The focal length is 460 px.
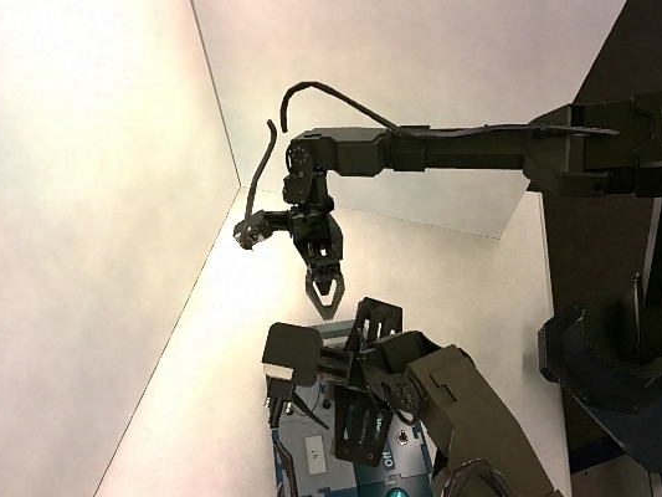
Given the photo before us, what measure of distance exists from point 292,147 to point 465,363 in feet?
1.039

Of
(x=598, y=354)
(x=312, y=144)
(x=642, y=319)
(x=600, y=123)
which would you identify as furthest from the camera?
(x=598, y=354)

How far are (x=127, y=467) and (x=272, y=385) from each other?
0.495m

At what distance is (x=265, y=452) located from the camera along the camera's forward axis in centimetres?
73.5

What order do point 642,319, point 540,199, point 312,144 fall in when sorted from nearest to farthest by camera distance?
point 312,144 < point 642,319 < point 540,199

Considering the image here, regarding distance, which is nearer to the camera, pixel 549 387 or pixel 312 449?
pixel 312 449

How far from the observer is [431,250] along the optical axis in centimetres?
95.2

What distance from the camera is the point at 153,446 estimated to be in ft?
2.426

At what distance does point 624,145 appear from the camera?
410 mm

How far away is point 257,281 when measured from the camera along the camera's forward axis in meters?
0.912

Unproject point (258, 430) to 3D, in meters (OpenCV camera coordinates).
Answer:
(-0.119, 0.299, 0.754)

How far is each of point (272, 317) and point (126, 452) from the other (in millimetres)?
328

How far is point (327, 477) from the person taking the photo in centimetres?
64.3

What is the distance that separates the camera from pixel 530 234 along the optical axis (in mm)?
973

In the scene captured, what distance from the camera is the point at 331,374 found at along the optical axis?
15.45 inches

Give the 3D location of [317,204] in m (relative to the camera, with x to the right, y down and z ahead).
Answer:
(-0.017, -0.054, 0.568)

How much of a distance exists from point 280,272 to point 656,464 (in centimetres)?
65.5

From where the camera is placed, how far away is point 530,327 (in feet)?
2.810

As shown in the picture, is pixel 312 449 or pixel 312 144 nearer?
pixel 312 144

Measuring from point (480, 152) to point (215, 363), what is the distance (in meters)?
0.585

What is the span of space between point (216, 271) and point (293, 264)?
15.7 centimetres

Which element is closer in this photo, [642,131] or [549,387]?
[642,131]

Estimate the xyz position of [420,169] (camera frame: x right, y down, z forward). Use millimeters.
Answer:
(95, -84, 497)
